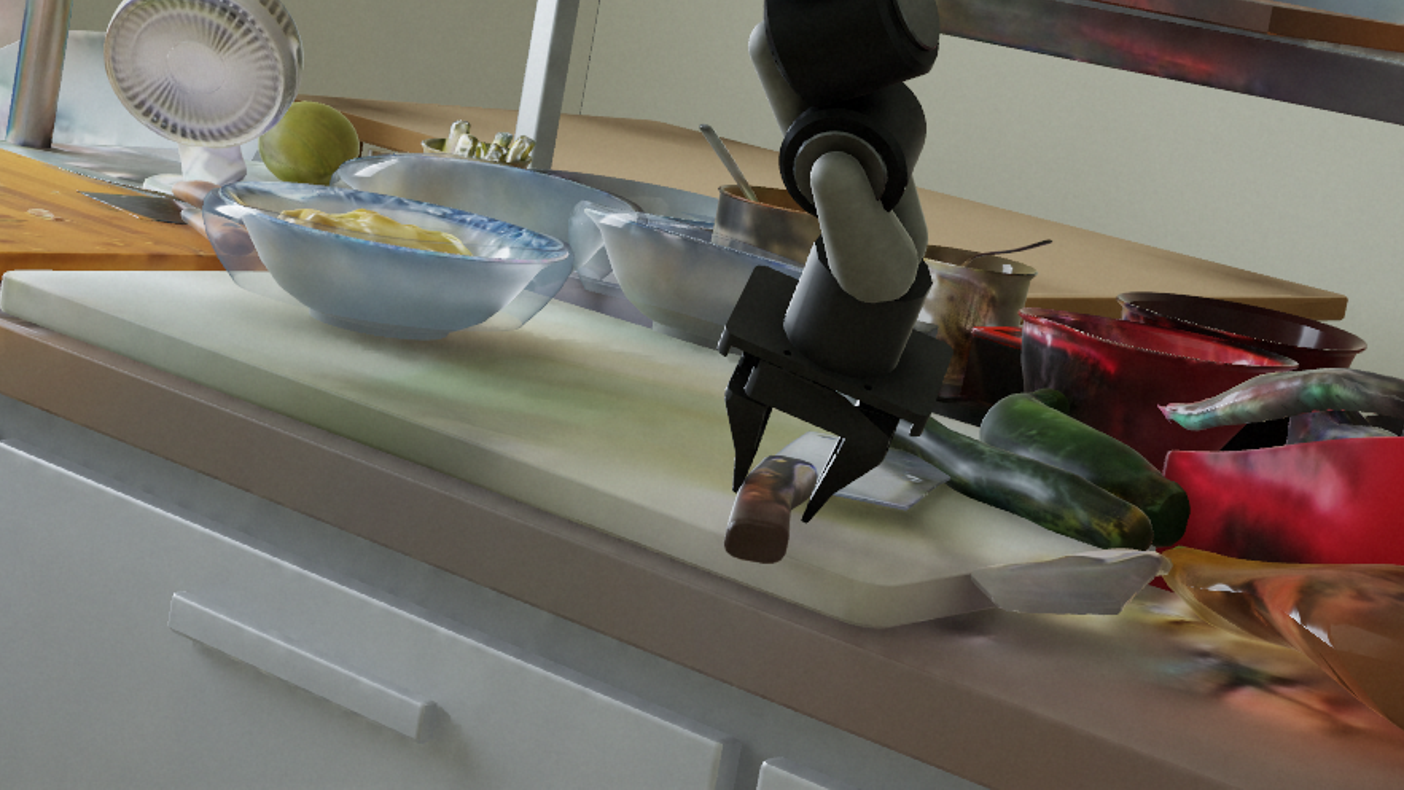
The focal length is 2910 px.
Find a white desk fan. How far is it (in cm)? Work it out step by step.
Pixel: (233, 78)
Edge pixels: (119, 101), (302, 41)
Span in the image = sqrt((302 - 119)^2 + (101 - 41)^2) = 193 px
Real span: about 15.2 cm
Distance from the camera = focal length * real span / span in the image = 2910 * 15.2 / 193 = 229.2 cm
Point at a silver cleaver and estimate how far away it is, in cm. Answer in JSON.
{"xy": [776, 483], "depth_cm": 139.0}
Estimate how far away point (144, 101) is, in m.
2.283
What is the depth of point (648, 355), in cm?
182.5
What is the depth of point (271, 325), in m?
1.688
